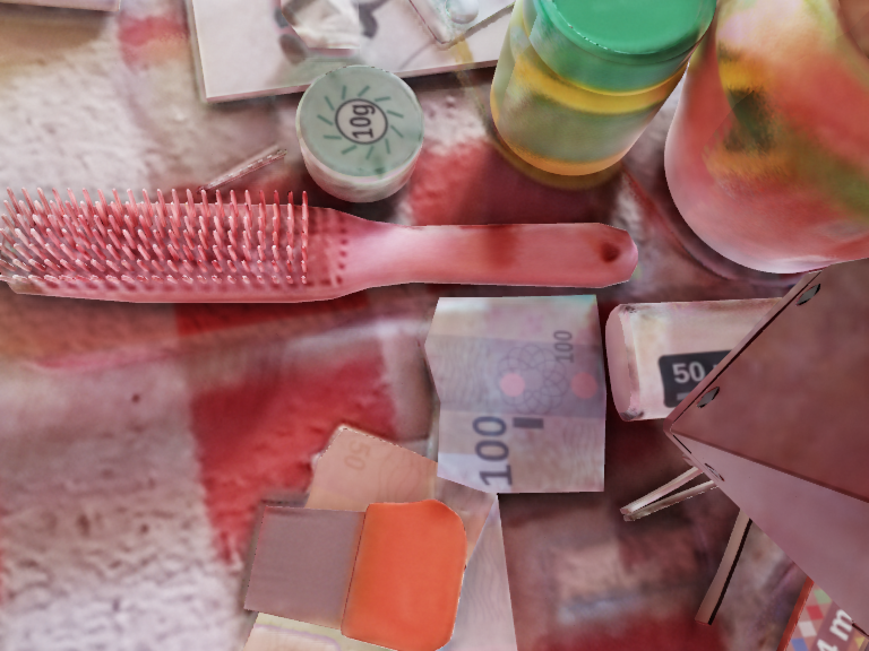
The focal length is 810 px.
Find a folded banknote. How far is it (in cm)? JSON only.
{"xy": [524, 404], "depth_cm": 30.6}
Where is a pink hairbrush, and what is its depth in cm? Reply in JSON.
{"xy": [134, 262], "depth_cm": 29.7}
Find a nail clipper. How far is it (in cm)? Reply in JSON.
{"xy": [705, 612], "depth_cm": 29.0}
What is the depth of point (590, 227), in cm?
31.9
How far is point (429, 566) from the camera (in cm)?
28.4
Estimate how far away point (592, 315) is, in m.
0.32
